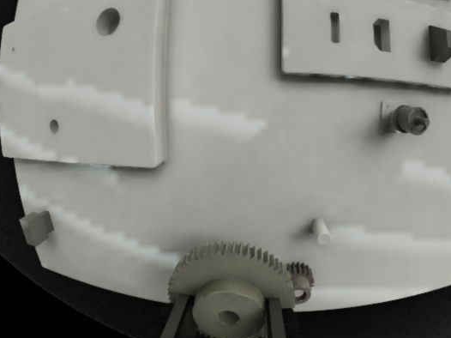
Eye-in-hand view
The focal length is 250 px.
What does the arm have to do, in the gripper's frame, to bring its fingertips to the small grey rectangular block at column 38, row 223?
Move 5.9 inches left, 0.7 inches up and 1.5 inches forward.
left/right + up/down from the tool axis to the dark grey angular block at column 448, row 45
4.5 inches right and 5.2 inches up to line up with the dark grey angular block at column 448, row 45.
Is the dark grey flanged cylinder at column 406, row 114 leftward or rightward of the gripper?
Hmm, right.
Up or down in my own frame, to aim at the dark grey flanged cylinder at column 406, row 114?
Nudge it up.
